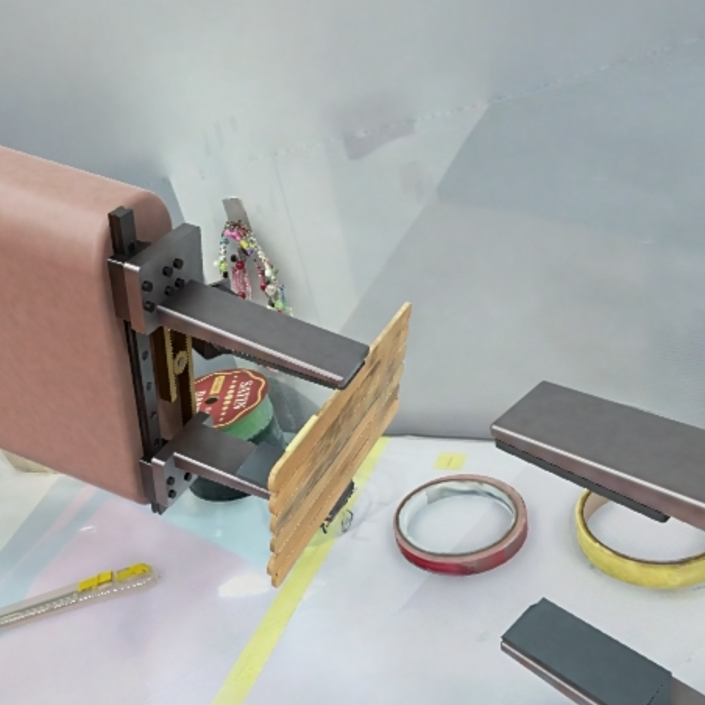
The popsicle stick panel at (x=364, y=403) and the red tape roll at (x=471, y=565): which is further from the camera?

the red tape roll

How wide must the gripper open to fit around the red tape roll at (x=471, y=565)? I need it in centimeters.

around 8.3 cm

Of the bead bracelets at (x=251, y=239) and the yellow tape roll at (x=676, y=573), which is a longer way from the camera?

the bead bracelets

